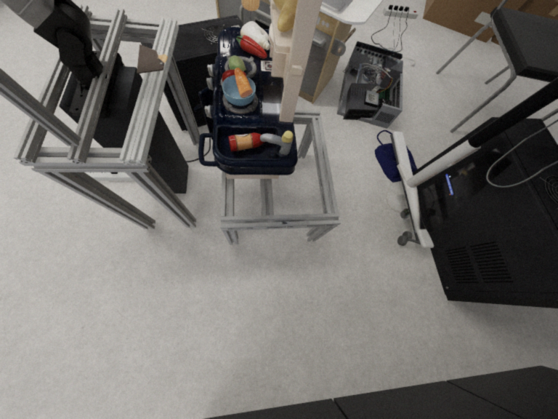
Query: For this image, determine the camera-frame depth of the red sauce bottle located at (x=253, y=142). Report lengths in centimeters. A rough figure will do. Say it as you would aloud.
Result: Forty-five centimetres
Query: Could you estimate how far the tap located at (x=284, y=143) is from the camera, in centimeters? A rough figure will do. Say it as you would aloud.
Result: Forty-two centimetres
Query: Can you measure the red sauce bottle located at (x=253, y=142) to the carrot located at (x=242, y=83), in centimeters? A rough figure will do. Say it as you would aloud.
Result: Thirteen centimetres
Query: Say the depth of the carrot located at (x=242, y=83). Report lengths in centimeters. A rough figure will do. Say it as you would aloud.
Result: Forty-five centimetres
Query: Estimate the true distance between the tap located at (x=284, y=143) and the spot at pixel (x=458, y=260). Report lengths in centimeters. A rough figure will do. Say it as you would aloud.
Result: Ninety-one centimetres
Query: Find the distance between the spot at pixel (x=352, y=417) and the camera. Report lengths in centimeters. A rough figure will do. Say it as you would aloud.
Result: Fifty-nine centimetres
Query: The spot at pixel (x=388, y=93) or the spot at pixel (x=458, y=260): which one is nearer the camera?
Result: The spot at pixel (x=458, y=260)
